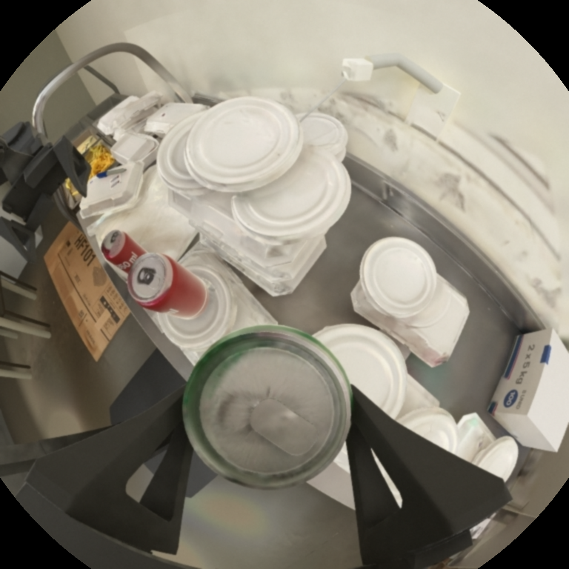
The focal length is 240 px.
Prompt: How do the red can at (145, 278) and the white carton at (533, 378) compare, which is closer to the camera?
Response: The red can

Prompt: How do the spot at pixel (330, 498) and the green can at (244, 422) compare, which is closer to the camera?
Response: The green can at (244, 422)

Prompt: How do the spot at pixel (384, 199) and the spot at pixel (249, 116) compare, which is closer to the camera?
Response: The spot at pixel (249, 116)

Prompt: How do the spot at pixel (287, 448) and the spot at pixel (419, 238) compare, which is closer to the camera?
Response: The spot at pixel (287, 448)

